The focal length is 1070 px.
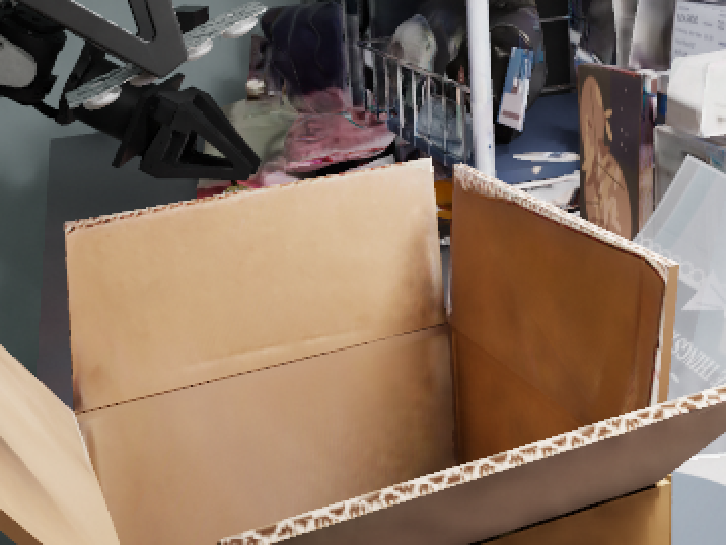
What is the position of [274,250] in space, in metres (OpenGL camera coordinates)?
(-0.033, 0.009, -0.401)

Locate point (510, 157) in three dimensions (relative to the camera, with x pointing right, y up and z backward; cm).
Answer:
(11.4, 9.0, -82.2)

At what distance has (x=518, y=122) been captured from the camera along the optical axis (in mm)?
780

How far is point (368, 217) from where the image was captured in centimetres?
41.4

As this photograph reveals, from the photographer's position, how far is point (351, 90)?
108.3 centimetres

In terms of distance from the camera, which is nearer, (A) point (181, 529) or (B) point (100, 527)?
(B) point (100, 527)

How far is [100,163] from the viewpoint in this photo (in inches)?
50.20

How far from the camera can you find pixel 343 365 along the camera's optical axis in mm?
415

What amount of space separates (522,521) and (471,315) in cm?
12.8

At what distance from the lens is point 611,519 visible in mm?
303

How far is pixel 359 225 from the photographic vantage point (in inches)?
16.26

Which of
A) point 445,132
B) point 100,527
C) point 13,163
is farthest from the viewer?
point 13,163

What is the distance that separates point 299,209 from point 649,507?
6.64 inches

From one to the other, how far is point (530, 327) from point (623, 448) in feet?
0.367

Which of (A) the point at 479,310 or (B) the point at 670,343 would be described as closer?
(B) the point at 670,343

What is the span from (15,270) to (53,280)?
0.648 m

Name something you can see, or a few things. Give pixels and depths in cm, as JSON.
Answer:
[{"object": "brown cardboard box", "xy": [319, 485], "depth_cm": 42.6}, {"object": "silver blister pack", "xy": [195, 39], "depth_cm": 42.6}, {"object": "white power adapter", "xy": [702, 92], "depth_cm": 57.4}]

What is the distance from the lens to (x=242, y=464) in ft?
1.344
